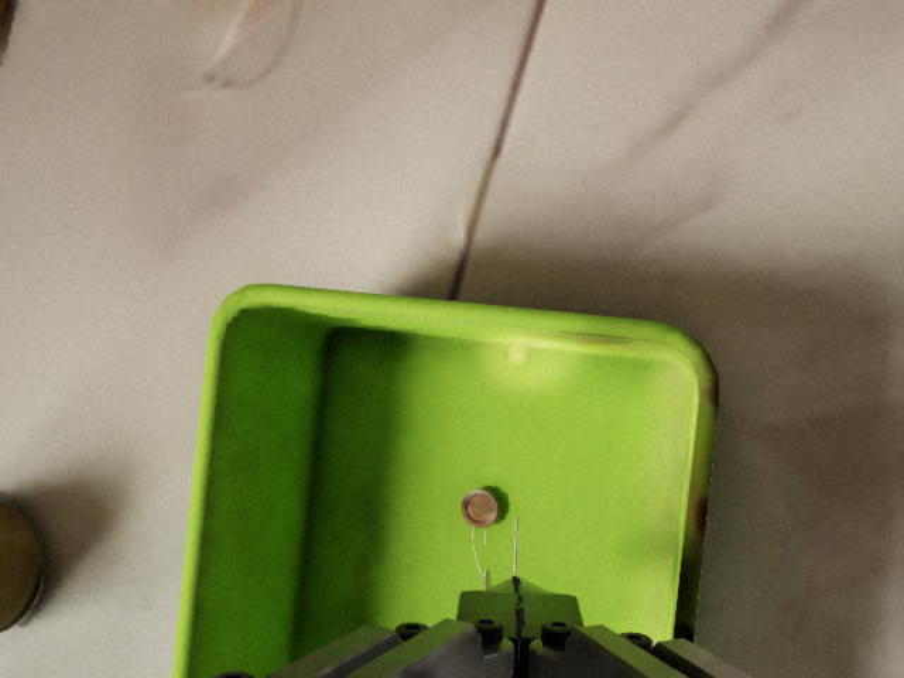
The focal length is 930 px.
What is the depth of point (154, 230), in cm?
30.1
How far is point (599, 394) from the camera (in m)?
0.25
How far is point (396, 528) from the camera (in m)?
0.27
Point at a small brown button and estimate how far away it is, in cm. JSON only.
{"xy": [486, 506], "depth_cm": 25.9}
